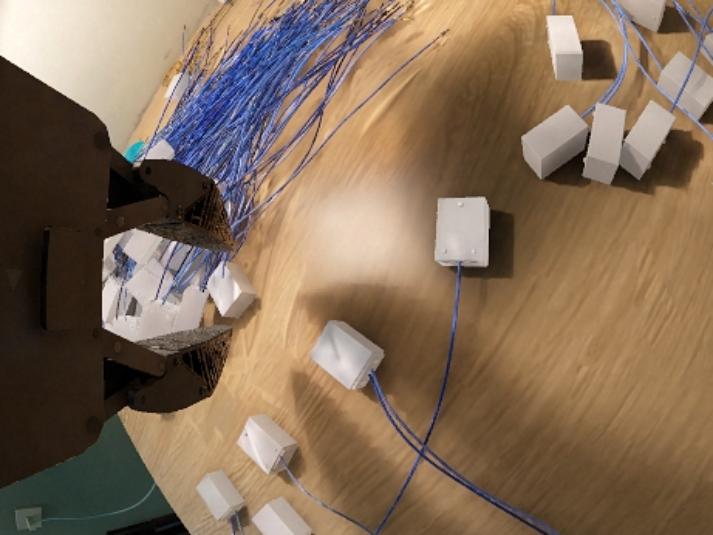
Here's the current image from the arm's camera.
i need the depth for the light grey block @ (x=610, y=149)
Give it in centimeters.
About 13cm.
Is the white block @ (x=240, y=296) farther from the camera than the surface at (x=84, y=88)? (Y/N)
N.
Depth reading at the surface at (x=192, y=65) in centimeters?
About 37cm.
Of the surface at (x=183, y=88) and the surface at (x=475, y=396), which one is farther from the camera?
The surface at (x=183, y=88).
Need depth of the surface at (x=463, y=243) from the camera. Give it in centimeters.
About 17cm.
Work out how far the surface at (x=333, y=470) is from the camera's viewpoint. Give it in centimeters.
About 20cm.
Say the depth of the surface at (x=486, y=432). Give it in centimeters.
About 16cm.
